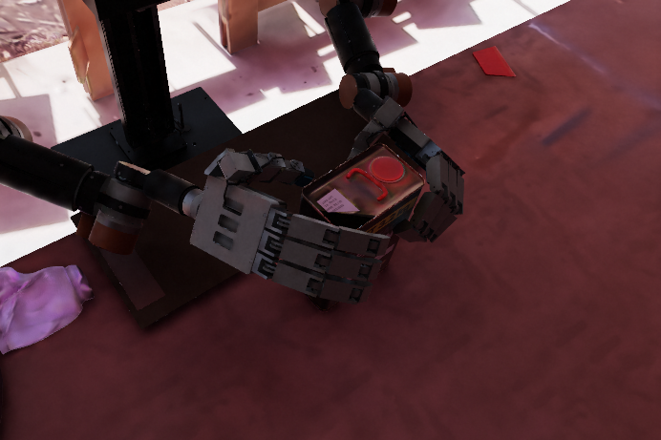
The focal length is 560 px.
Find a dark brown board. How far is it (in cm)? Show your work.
Position in the image: (134, 273)
Edge pixels: (118, 279), (144, 263)
Apparent size = sqrt((144 - 118)^2 + (279 - 263)^2) = 31 px
Real size ≈ 4.9 cm
Depth = focal length * real size / apparent size = 560 * 4.9 / 31 = 88.5 cm
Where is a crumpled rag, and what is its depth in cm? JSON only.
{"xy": [52, 294], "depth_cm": 90.1}
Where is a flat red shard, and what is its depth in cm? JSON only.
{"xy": [493, 68], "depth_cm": 134.0}
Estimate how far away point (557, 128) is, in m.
1.24
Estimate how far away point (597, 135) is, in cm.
123.8
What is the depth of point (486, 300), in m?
0.98
